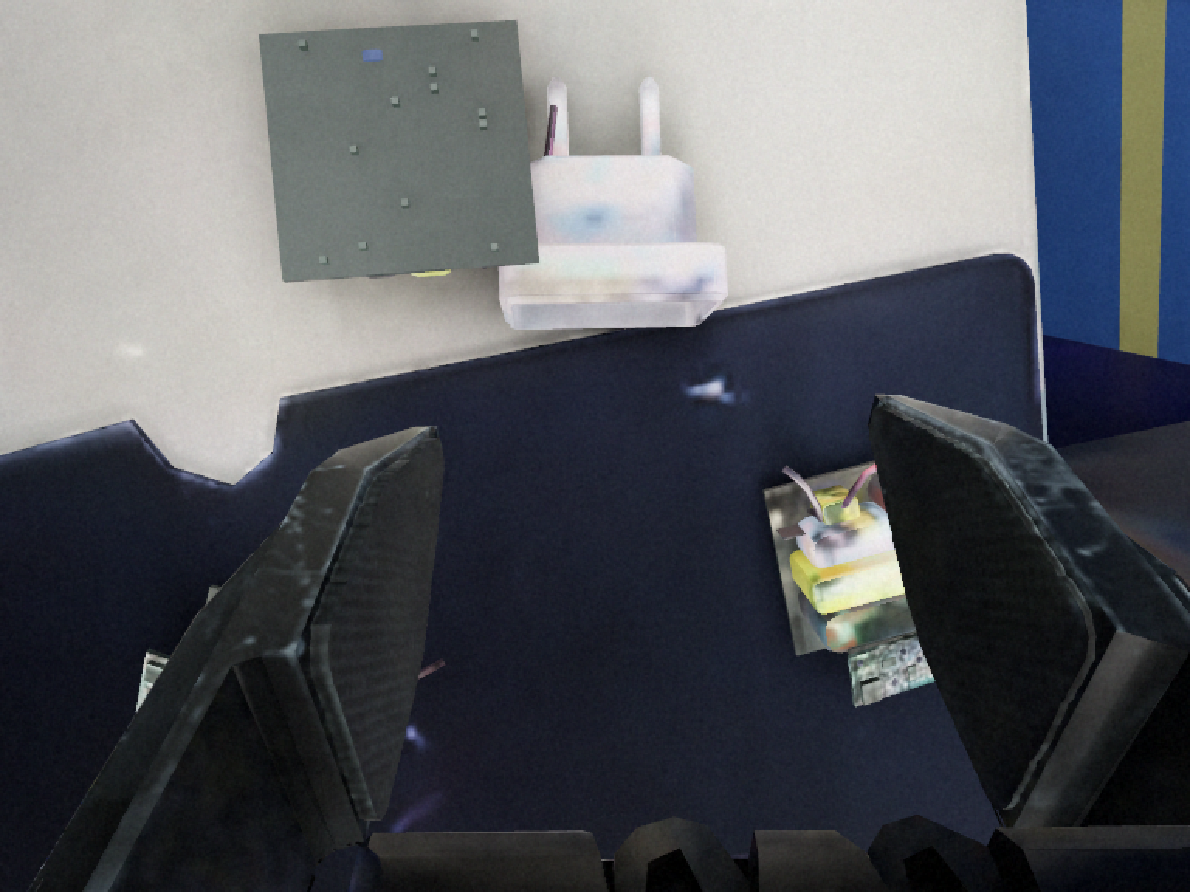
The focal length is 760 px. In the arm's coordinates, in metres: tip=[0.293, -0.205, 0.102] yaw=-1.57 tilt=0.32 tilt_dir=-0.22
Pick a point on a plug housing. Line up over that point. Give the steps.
Plug housing: at (592, 271)
Where the gripper would land: (609, 357)
Error right in the picture ≈ -0.005 m
Error up in the picture ≈ 0.020 m
Picture right, in the arm's axes = (cos(yaw), sin(yaw)) = (cos(-1.57), sin(-1.57)) = (0.001, -1.000)
Picture up, in the arm's axes = (-sin(yaw), cos(yaw)) = (1.000, 0.001)
Move = error right × picture right + error up × picture up = -0.005 × (0.001, -1.000) + 0.020 × (1.000, 0.001) = (0.020, 0.005) m
New position = tip + move = (0.293, -0.205) + (0.020, 0.005) = (0.313, -0.200) m
Length of the move = √(0.020² + 0.005²) = 0.021 m
Already lined up (within 0.02 m)? 0.021 ≥ 0.02, so no
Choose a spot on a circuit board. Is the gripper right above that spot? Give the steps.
Circuit board: at (408, 138)
Where the gripper would land: (609, 357)
Error right in the picture ≈ -0.037 m
Error up in the picture ≈ 0.044 m
Picture right, in the arm's axes = (cos(yaw), sin(yaw)) = (cos(-1.57), sin(-1.57)) = (0.001, -1.000)
Picture up, in the arm's axes = (-sin(yaw), cos(yaw)) = (1.000, 0.001)
Move = error right × picture right + error up × picture up = -0.037 × (0.001, -1.000) + 0.044 × (1.000, 0.001) = (0.044, 0.037) m
New position = tip + move = (0.293, -0.205) + (0.044, 0.037) = (0.337, -0.168) m
Length of the move = √(0.044² + 0.037²) = 0.057 m
Lined up (within 0.02 m)? 0.057 ≥ 0.02, so no
